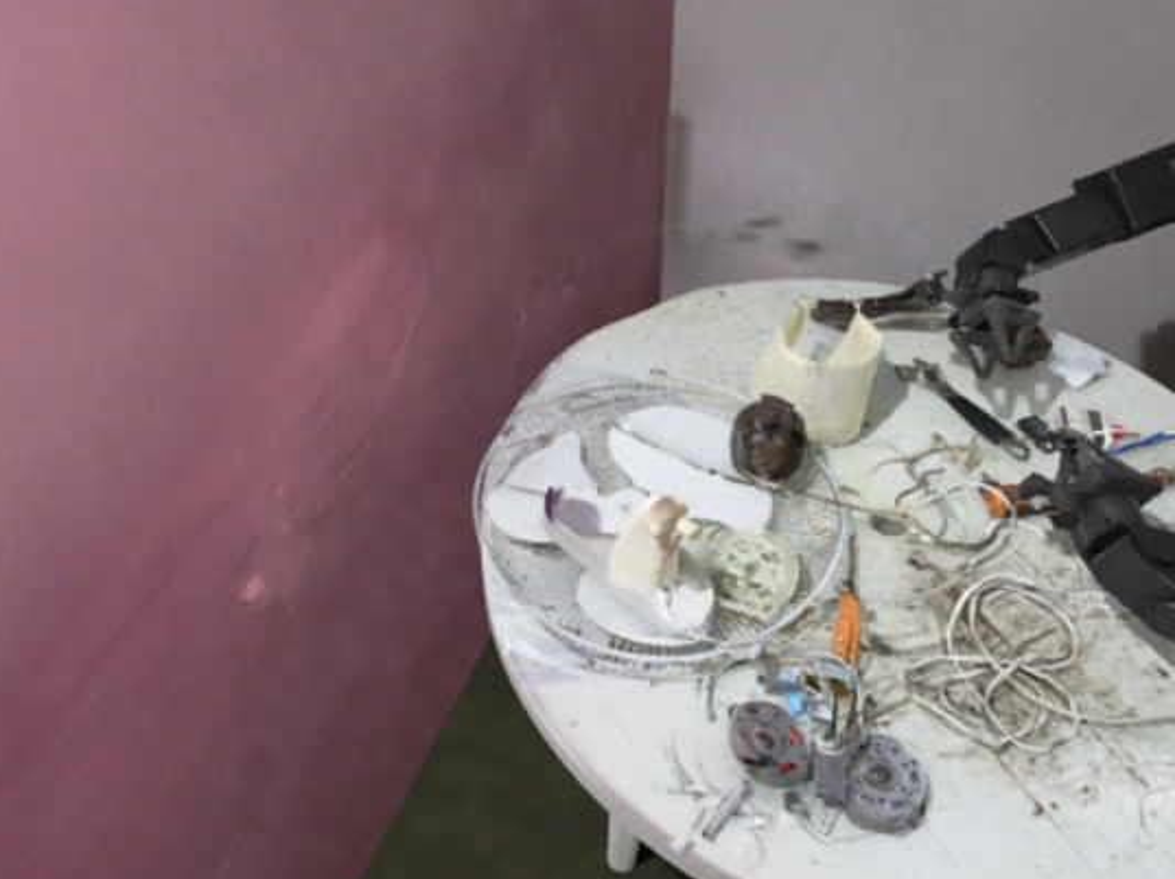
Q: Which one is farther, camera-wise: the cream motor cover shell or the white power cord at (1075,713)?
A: cream motor cover shell
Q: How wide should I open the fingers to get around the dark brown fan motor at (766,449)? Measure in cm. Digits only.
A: 10.3
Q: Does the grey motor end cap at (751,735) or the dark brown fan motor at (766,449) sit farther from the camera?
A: dark brown fan motor
